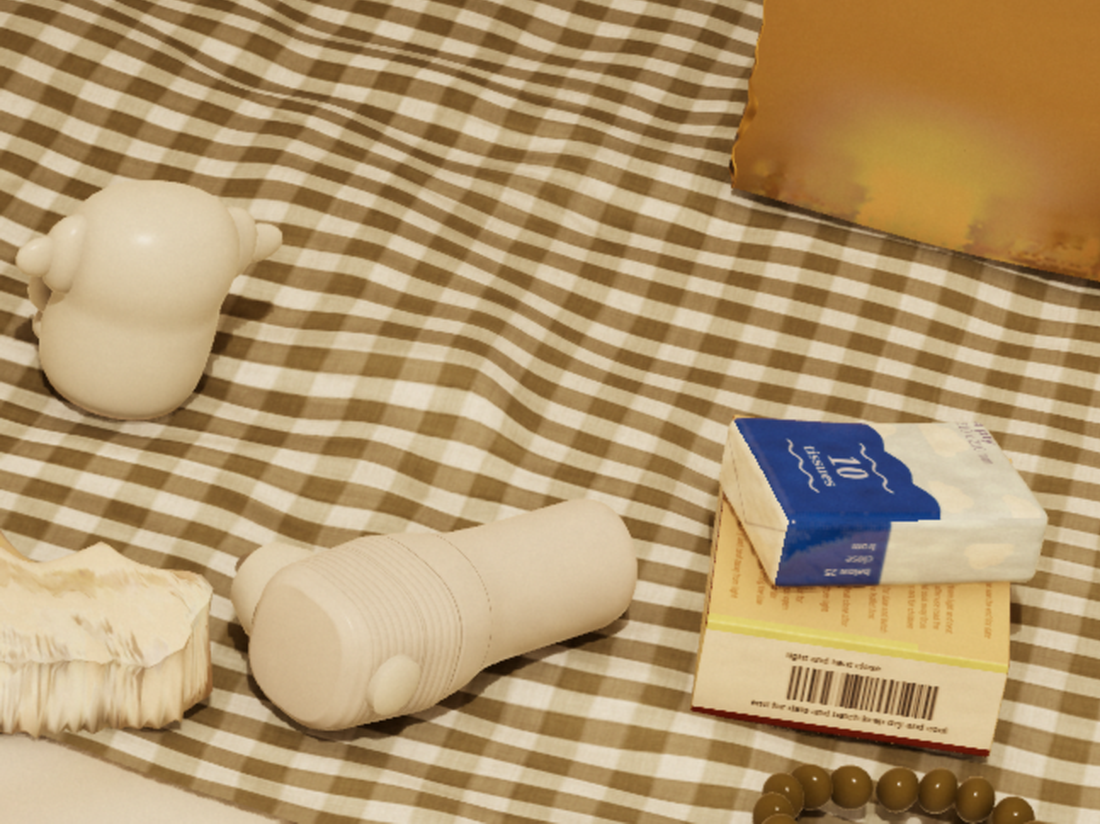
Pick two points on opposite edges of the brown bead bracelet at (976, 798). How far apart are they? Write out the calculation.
Physical size ≈ 3.8 cm
Opposite edges: (877, 784), (1031, 806)
Size in pixels = √((1031 - 877)² + (806 - 784)²) = 156 px
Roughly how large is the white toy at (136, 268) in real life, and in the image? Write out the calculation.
Physical size ≈ 6.5 cm
Opposite edges: (61, 395), (187, 185)
Size in pixels = √((187 - 61)² + (395 - 185)²) = 245 px
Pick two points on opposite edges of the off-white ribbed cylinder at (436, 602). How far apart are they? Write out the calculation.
Physical size ≈ 4.0 cm
Opposite edges: (427, 533), (450, 694)
Size in pixels = √((450 - 427)² + (694 - 533)²) = 163 px
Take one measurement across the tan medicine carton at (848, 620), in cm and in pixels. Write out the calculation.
Physical size ≈ 7.7 cm
Opposite edges: (704, 599), (1009, 645)
Size in pixels = √((1009 - 704)² + (645 - 599)²) = 308 px
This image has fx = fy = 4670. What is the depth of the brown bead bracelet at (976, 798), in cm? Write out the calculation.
Depth = focal length × physical size / size in pixels = 4670 × 3.8 / 156 = 113.8 cm
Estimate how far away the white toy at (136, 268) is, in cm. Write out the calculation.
Depth = focal length × physical size / size in pixels = 4670 × 6.5 / 245 = 123.9 cm
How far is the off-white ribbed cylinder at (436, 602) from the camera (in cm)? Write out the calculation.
Depth = focal length × physical size / size in pixels = 4670 × 4.0 / 163 = 114.6 cm
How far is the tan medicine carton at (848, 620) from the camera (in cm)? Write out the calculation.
Depth = focal length × physical size / size in pixels = 4670 × 7.7 / 308 = 116.8 cm
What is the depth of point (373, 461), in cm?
123.6
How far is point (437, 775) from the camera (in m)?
1.12
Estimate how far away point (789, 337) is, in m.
1.35
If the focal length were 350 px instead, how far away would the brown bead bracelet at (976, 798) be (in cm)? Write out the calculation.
Depth = focal length × physical size / size in pixels = 350 × 3.8 / 156 = 8.5 cm
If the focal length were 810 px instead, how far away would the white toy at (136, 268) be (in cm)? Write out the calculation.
Depth = focal length × physical size / size in pixels = 810 × 6.5 / 245 = 21.5 cm
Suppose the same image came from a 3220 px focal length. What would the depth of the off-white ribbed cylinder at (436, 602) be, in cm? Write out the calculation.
Depth = focal length × physical size / size in pixels = 3220 × 4.0 / 163 = 79.0 cm
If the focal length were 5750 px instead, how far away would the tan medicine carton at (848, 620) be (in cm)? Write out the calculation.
Depth = focal length × physical size / size in pixels = 5750 × 7.7 / 308 = 143.8 cm
